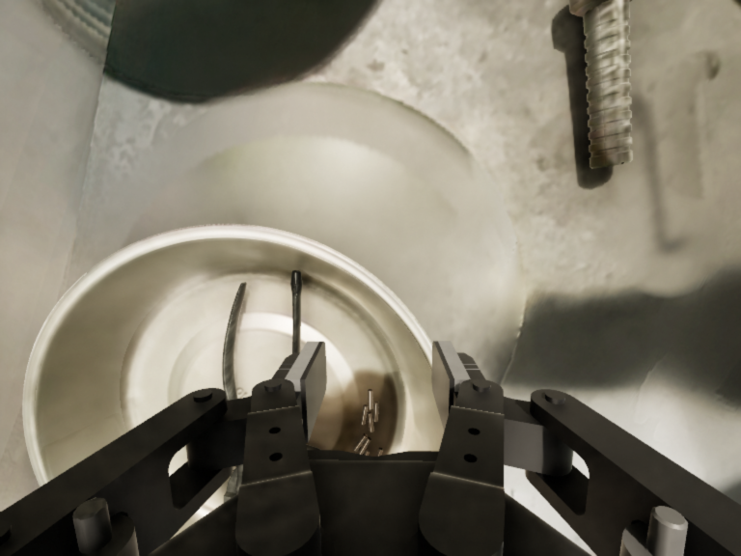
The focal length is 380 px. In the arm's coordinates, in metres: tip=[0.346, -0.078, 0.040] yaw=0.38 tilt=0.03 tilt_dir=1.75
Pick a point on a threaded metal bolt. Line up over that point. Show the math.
Threaded metal bolt: at (607, 47)
Where the gripper would land: (379, 320)
Offset right in the picture ≈ 0.114 m
Offset up in the picture ≈ 0.141 m
Picture right, in the arm's axes = (cos(yaw), sin(yaw)) = (cos(0.38), sin(0.38)) = (0.929, 0.371)
Picture up, in the arm's axes = (-sin(yaw), cos(yaw)) = (-0.371, 0.929)
Move = offset right · picture right + offset up · picture up = 0.114 · (0.929, 0.371) + 0.141 · (-0.371, 0.929) = (0.054, 0.173) m
Goal = tip + move = (0.346, -0.078) + (0.054, 0.173) = (0.400, 0.095) m
Length of the move = √(0.054² + 0.173²) = 0.181 m
Lined up before the move (within 0.02 m)? 0.181 ≥ 0.02, so no
